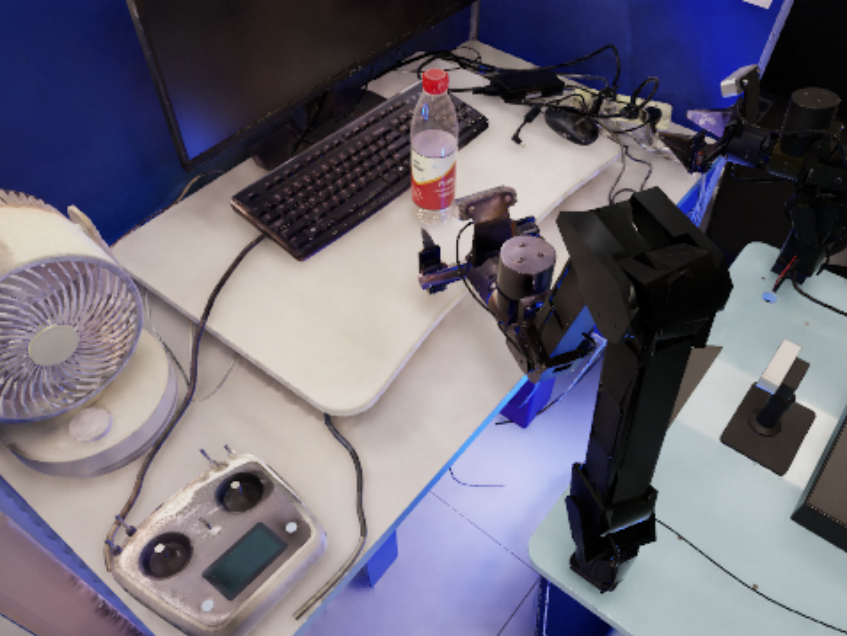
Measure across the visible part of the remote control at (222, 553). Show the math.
Physical size ≈ 16.3 cm
Opposite edges: (168, 499), (274, 605)
Apparent size = √((274 - 168)² + (605 - 499)²) = 150 px
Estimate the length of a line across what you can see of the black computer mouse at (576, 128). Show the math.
Physical size ≈ 9.5 cm
Opposite edges: (545, 120), (598, 135)
Apparent size = √((598 - 545)² + (135 - 120)²) = 55 px
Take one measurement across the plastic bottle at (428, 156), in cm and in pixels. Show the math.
Physical size ≈ 5.9 cm
Opposite edges: (412, 156), (456, 158)
Apparent size = √((456 - 412)² + (158 - 156)²) = 44 px
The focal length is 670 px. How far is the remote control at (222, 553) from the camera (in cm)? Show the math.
Distance from the camera = focal length · physical size / apparent size = 670 · 16.3 / 150 = 72.8 cm
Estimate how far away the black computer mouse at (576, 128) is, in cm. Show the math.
Distance from the camera = focal length · physical size / apparent size = 670 · 9.5 / 55 = 115.7 cm
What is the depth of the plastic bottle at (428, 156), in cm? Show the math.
Distance from the camera = focal length · physical size / apparent size = 670 · 5.9 / 44 = 89.8 cm
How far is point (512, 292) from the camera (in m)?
0.708
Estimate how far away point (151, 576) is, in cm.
66.8
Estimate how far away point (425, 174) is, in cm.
91.6
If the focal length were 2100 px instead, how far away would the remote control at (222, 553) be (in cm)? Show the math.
Distance from the camera = focal length · physical size / apparent size = 2100 · 16.3 / 150 = 228.2 cm
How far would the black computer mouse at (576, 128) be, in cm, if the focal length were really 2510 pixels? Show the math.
Distance from the camera = focal length · physical size / apparent size = 2510 · 9.5 / 55 = 433.5 cm
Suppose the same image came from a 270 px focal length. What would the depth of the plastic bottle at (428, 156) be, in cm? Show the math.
Distance from the camera = focal length · physical size / apparent size = 270 · 5.9 / 44 = 36.2 cm
